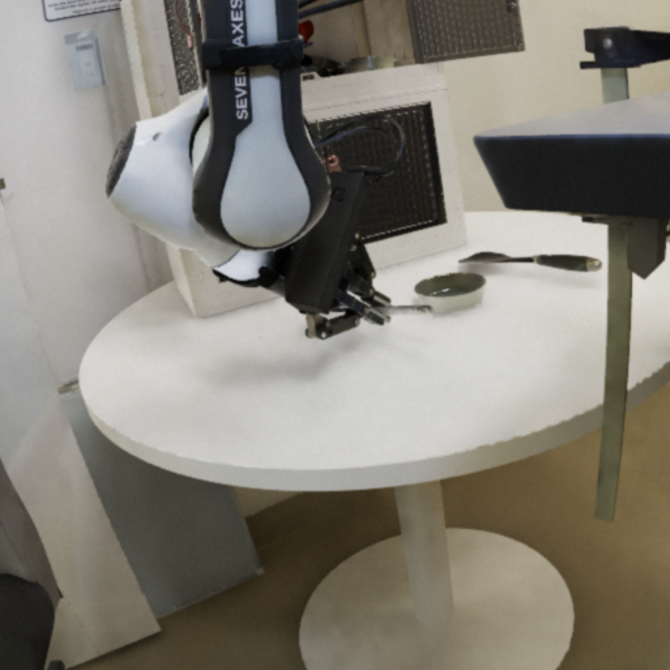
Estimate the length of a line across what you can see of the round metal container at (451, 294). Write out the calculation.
Physical size ≈ 9.4 cm
Opposite edges: (415, 292), (484, 292)
Size in pixels = 484 − 415 = 69 px
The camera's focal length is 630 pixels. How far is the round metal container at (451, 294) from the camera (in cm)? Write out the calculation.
Distance from the camera = focal length × physical size ÷ size in pixels = 630 × 9.4 ÷ 69 = 85.8 cm
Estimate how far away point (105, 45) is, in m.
1.050
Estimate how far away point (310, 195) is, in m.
0.434
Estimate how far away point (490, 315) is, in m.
0.756
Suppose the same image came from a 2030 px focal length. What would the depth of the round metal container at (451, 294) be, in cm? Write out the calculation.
Distance from the camera = focal length × physical size ÷ size in pixels = 2030 × 9.4 ÷ 69 = 276.6 cm
